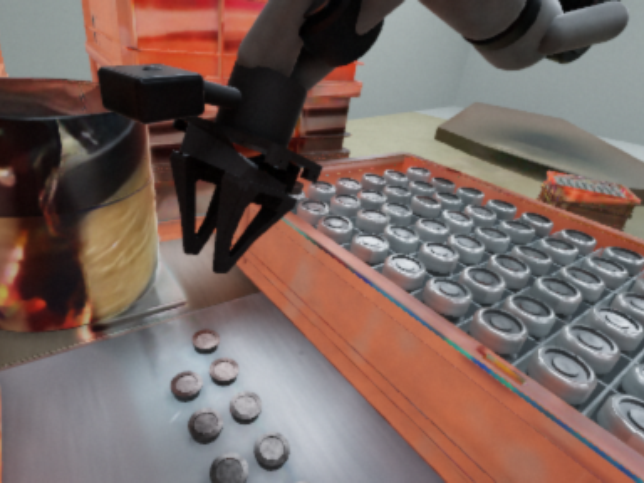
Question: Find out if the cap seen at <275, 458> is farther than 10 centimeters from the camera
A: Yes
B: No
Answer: A

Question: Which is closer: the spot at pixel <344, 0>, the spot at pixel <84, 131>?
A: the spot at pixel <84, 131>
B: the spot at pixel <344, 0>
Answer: B

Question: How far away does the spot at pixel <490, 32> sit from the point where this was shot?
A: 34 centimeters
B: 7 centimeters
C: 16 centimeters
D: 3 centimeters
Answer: A

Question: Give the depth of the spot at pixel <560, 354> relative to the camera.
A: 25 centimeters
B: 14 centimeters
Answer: A

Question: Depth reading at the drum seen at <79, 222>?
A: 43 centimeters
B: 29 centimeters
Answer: B

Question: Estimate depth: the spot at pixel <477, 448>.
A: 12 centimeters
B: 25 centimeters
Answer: B

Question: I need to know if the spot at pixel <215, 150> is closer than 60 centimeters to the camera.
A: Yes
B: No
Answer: A

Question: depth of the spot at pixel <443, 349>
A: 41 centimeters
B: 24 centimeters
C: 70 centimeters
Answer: B

